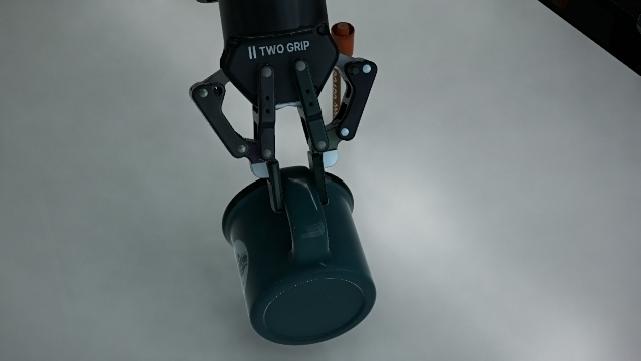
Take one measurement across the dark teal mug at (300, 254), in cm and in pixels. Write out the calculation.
True size ≈ 9.3 cm
Opposite edges: (239, 274), (359, 237)
Size in pixels = √((359 - 239)² + (274 - 237)²) = 126 px
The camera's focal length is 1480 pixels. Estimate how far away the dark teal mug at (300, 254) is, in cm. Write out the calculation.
Depth = focal length × true size / size in pixels = 1480 × 9.3 / 126 = 109.2 cm
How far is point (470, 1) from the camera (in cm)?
143.4
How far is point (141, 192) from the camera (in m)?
1.270
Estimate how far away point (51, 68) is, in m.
1.374
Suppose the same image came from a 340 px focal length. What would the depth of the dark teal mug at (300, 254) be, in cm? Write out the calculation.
Depth = focal length × true size / size in pixels = 340 × 9.3 / 126 = 25.1 cm
